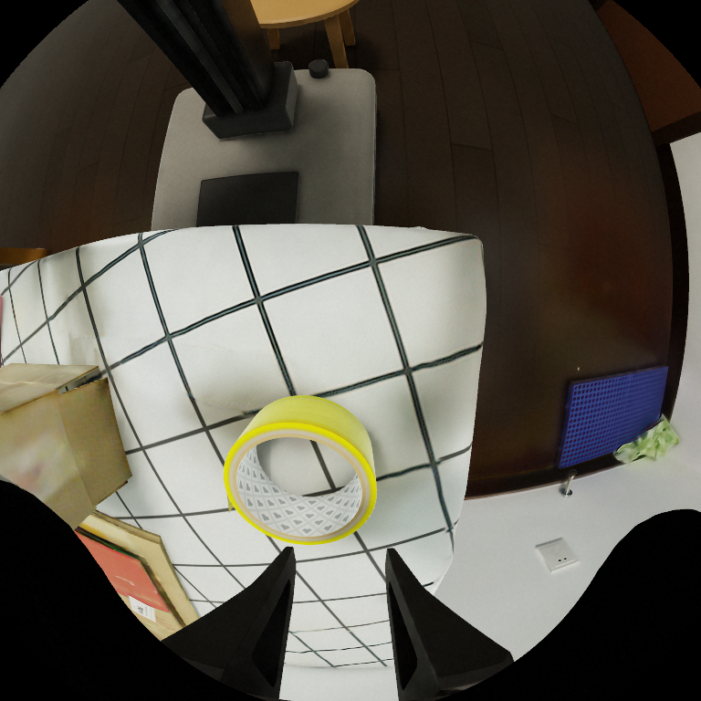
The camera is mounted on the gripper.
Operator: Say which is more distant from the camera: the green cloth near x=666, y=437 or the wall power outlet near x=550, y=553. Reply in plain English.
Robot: For the green cloth near x=666, y=437 versus the wall power outlet near x=550, y=553, the deeper object is the green cloth.
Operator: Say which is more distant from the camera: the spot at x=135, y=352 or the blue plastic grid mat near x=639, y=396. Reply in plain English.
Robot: For the spot at x=135, y=352 versus the blue plastic grid mat near x=639, y=396, the deeper object is the blue plastic grid mat near x=639, y=396.
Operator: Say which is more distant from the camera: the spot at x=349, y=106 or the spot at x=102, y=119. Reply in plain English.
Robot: For the spot at x=349, y=106 versus the spot at x=102, y=119, the deeper object is the spot at x=102, y=119.
